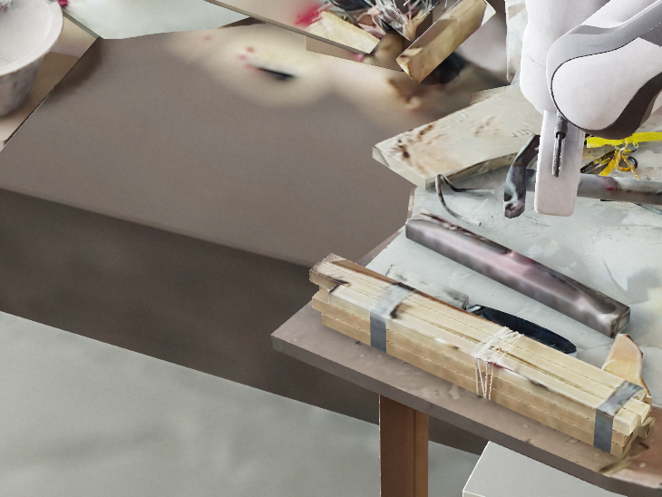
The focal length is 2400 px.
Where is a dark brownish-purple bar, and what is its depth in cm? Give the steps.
Position in the image: (600, 308)
Edges: (509, 288), (525, 255)
Size in the image = √((525 − 509)² + (288 − 255)²) = 37 px
Real size ≈ 3.4 cm
Depth = focal length × real size / size in the image = 2400 × 3.4 / 37 = 220.5 cm
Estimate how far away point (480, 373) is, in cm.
208.1
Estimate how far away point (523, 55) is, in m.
2.13
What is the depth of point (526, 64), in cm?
213.0
